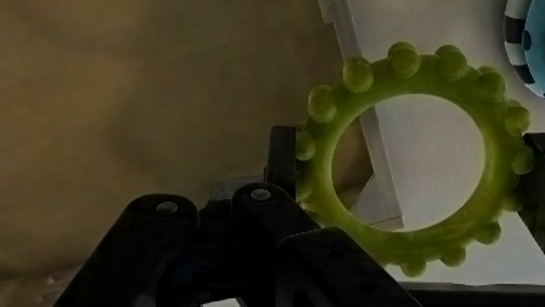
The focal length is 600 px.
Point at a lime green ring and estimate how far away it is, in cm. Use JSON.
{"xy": [501, 133], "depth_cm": 15.5}
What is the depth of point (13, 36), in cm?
34.5
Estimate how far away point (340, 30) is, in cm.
29.4
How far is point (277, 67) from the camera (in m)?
0.35
